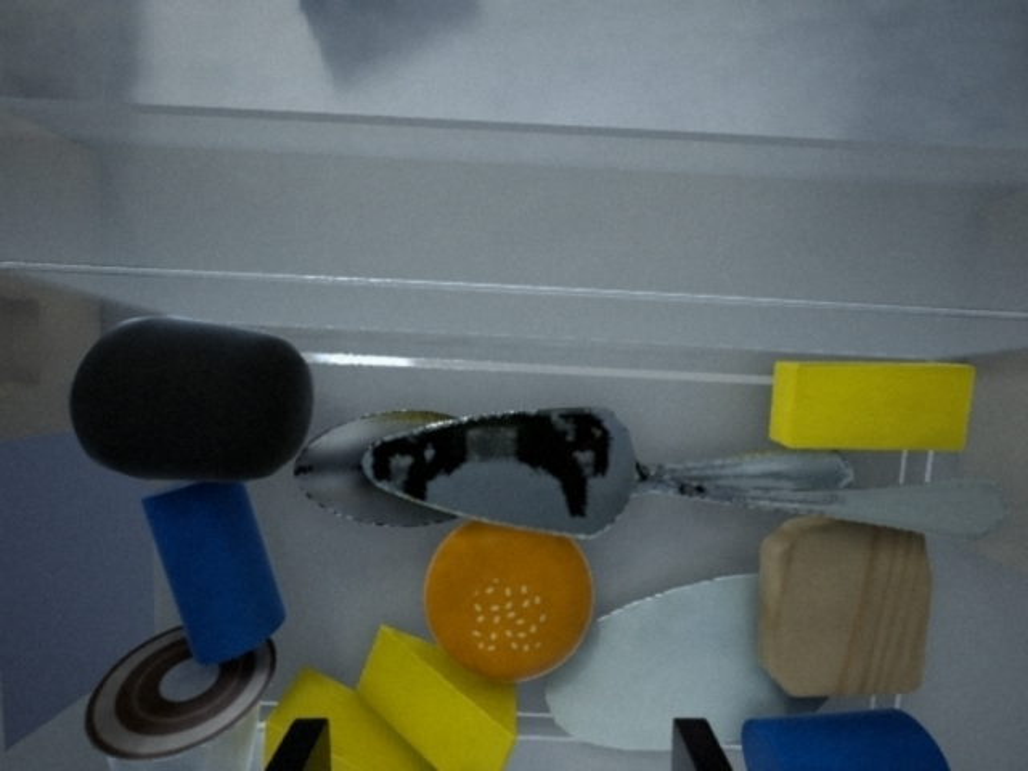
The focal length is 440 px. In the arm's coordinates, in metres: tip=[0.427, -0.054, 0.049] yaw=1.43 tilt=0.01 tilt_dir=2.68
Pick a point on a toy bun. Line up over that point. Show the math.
Toy bun: pixel (545, 595)
Spot straight below the gripper: (504, 615)
Offset right in the image ≈ 0.013 m
Offset up in the image ≈ 0.007 m
Image right, in the arm's axes = (cos(yaw), sin(yaw)) = (cos(1.43), sin(1.43)) = (0.140, 0.990)
Image up, in the arm's axes = (-sin(yaw), cos(yaw)) = (-0.990, 0.140)
Move = offset right × image right + offset up × image up = 0.013 × (0.140, 0.990) + 0.007 × (-0.990, 0.140) = (-0.005, 0.014) m
Goal = tip + move = (0.427, -0.054) + (-0.005, 0.014) = (0.422, -0.040) m
Distance to move = √((-0.005)² + 0.014²) = 0.015 m
Lined up to begin with (within 0.02 m)? 0.015 < 0.02, so yes
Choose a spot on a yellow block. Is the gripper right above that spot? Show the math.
Yellow block: pixel (868, 405)
Spot straight below the gripper: (504, 615)
Offset right in the image ≈ 0.121 m
Offset up in the image ≈ 0.071 m
Image right, in the arm's axes = (cos(yaw), sin(yaw)) = (cos(1.43), sin(1.43)) = (0.140, 0.990)
Image up, in the arm's axes = (-sin(yaw), cos(yaw)) = (-0.990, 0.140)
Move = offset right × image right + offset up × image up = 0.121 × (0.140, 0.990) + 0.071 × (-0.990, 0.140) = (-0.053, 0.130) m
Goal = tip + move = (0.427, -0.054) + (-0.053, 0.130) = (0.374, 0.076) m
Distance to move = √((-0.053)² + 0.130²) = 0.140 m
Lined up (within 0.02 m)? 0.140 ≥ 0.02, so no
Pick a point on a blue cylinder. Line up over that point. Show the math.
Blue cylinder: pixel (216, 567)
Spot straight below the gripper: (504, 615)
Offset right in the image ≈ -0.092 m
Offset up in the image ≈ 0.020 m
Image right, in the arm's axes = (cos(yaw), sin(yaw)) = (cos(1.43), sin(1.43)) = (0.140, 0.990)
Image up, in the arm's axes = (-sin(yaw), cos(yaw)) = (-0.990, 0.140)
Move = offset right × image right + offset up × image up = -0.092 × (0.140, 0.990) + 0.020 × (-0.990, 0.140) = (-0.033, -0.088) m
Goal = tip + move = (0.427, -0.054) + (-0.033, -0.088) = (0.394, -0.142) m
Distance to move = √((-0.033)² + (-0.088)²) = 0.094 m
Lined up to begin with (within 0.02 m)? 0.094 ≥ 0.02, so no
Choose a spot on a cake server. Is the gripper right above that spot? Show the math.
Cake server: pixel (503, 466)
Spot straight below the gripper: (504, 615)
Offset right in the image ≈ 0.000 m
Offset up in the image ≈ 0.050 m
Image right, in the arm's axes = (cos(yaw), sin(yaw)) = (cos(1.43), sin(1.43)) = (0.140, 0.990)
Image up, in the arm's axes = (-sin(yaw), cos(yaw)) = (-0.990, 0.140)
Move = offset right × image right + offset up × image up = 0.000 × (0.140, 0.990) + 0.050 × (-0.990, 0.140) = (-0.050, 0.007) m
Goal = tip + move = (0.427, -0.054) + (-0.050, 0.007) = (0.377, -0.047) m
Distance to move = √((-0.050)² + 0.007²) = 0.050 m
Lined up (within 0.02 m)? 0.050 ≥ 0.02, so no
